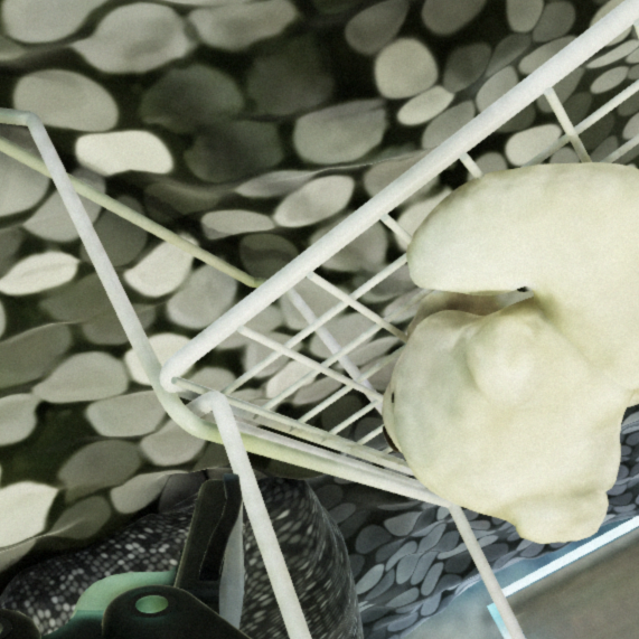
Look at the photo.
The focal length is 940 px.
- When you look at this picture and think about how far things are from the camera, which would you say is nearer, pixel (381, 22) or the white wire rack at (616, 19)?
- the white wire rack at (616, 19)
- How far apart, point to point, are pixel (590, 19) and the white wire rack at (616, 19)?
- 24 centimetres
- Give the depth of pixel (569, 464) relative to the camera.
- 28 centimetres
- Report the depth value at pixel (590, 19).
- 47 centimetres
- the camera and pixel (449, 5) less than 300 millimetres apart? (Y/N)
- N
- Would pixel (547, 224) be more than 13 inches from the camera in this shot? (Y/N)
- N
